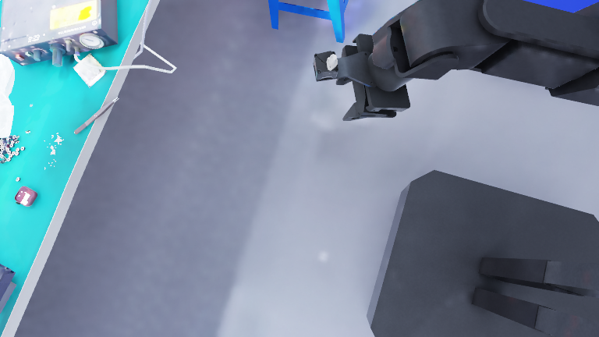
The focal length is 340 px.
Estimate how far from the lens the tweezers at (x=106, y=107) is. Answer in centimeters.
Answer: About 72.8 centimetres from the camera.
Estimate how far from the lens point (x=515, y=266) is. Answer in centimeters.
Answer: About 83.7 centimetres from the camera.
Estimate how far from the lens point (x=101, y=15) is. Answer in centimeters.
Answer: About 72.4 centimetres from the camera.
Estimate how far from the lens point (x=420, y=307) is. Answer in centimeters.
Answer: About 104.6 centimetres from the camera.
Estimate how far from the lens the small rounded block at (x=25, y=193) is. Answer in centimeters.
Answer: About 70.1 centimetres from the camera.
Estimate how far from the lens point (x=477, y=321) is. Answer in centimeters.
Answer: About 101.8 centimetres from the camera.
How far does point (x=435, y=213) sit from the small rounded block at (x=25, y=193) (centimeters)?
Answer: The distance is about 108.8 centimetres.
